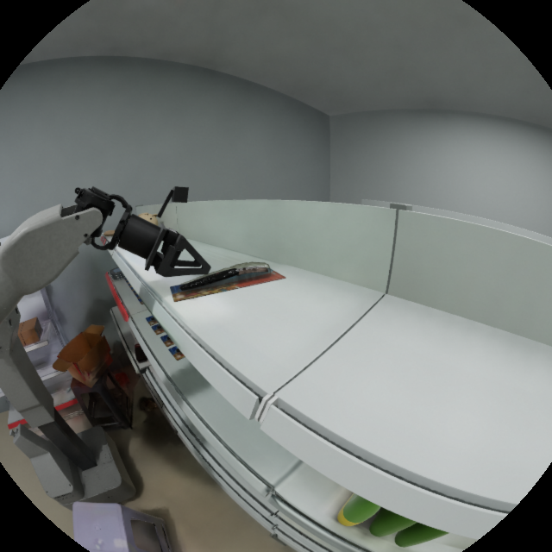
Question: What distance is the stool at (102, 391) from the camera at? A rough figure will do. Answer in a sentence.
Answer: The estimated depth of the stool at (102, 391) from the camera is 111 centimeters.

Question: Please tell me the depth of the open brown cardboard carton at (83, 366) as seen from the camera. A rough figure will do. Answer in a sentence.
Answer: The depth of the open brown cardboard carton at (83, 366) is 100 centimeters.

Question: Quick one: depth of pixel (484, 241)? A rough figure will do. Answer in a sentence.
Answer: Looking through the camera, pixel (484, 241) is about 24 centimeters away.

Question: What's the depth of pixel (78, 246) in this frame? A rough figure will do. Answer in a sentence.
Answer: From the viewpoint of this photo, pixel (78, 246) is 23 centimeters away.

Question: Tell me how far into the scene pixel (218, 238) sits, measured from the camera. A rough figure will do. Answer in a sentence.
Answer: Seen from the camera, pixel (218, 238) lies at a depth of 73 centimeters.

